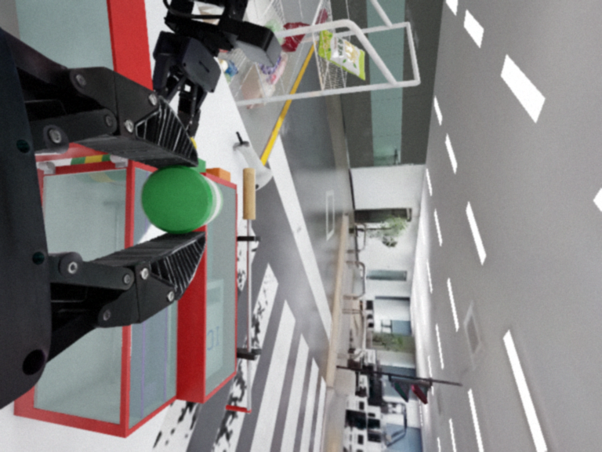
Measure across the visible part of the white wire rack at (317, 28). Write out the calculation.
Physical size ≈ 36.2 cm
Opposite edges: (317, 6), (327, 94)
Size in pixels = √((327 − 317)² + (94 − 6)²) = 89 px
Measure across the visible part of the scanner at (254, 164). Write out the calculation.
Physical size ≈ 17.5 cm
Opposite edges: (236, 131), (265, 184)
Size in pixels = √((265 − 236)² + (184 − 131)²) = 60 px
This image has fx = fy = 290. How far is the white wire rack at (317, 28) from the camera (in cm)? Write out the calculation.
Depth = focal length × physical size ÷ size in pixels = 290 × 36.2 ÷ 89 = 118.0 cm
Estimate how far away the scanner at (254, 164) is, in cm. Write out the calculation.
Depth = focal length × physical size ÷ size in pixels = 290 × 17.5 ÷ 60 = 84.6 cm
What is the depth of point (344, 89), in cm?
127.6
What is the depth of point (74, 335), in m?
0.097
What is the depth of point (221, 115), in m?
0.801
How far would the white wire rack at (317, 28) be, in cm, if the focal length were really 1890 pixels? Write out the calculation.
Depth = focal length × physical size ÷ size in pixels = 1890 × 36.2 ÷ 89 = 768.7 cm
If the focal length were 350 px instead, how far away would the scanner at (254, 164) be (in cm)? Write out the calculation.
Depth = focal length × physical size ÷ size in pixels = 350 × 17.5 ÷ 60 = 102.1 cm
